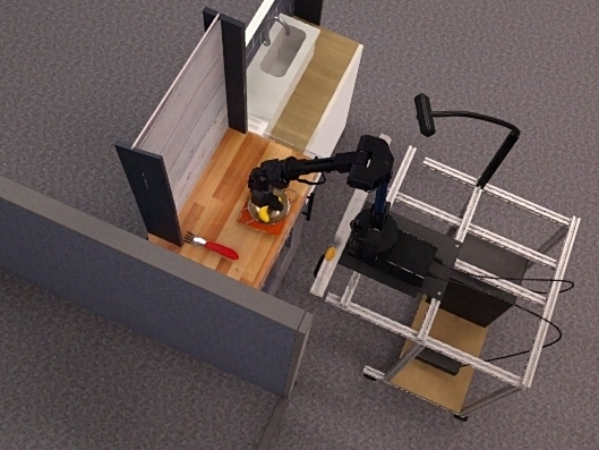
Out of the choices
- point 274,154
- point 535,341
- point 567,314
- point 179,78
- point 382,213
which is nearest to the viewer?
point 179,78

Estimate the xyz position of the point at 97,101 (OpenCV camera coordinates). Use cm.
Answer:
(-69.7, -42.9, 241.2)

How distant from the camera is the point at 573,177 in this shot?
7.906 ft

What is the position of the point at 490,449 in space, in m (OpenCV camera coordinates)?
(0.580, 0.680, 2.028)

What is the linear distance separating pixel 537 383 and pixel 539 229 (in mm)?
536

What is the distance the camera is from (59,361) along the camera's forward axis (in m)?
2.064

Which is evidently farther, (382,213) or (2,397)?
(2,397)

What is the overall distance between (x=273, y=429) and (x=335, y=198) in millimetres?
783

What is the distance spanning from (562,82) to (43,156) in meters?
1.906

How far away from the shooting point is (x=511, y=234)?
7.573 ft

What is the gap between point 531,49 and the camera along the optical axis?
2620 mm

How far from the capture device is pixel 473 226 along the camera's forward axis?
1.673 metres

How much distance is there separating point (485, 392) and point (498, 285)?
0.617 metres

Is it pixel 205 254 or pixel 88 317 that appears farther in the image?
pixel 88 317

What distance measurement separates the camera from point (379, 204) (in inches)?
54.74

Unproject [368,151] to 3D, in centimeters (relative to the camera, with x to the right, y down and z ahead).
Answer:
(12.9, -13.7, 125.7)

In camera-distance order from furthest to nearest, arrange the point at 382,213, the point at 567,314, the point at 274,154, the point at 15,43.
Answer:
1. the point at 15,43
2. the point at 567,314
3. the point at 274,154
4. the point at 382,213

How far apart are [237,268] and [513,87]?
58.93 inches

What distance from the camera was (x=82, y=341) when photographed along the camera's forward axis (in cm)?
209.0

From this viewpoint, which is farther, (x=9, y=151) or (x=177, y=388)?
(x=9, y=151)

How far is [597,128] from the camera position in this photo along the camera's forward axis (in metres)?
2.497

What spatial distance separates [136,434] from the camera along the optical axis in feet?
6.545

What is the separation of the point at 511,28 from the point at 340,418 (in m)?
1.654
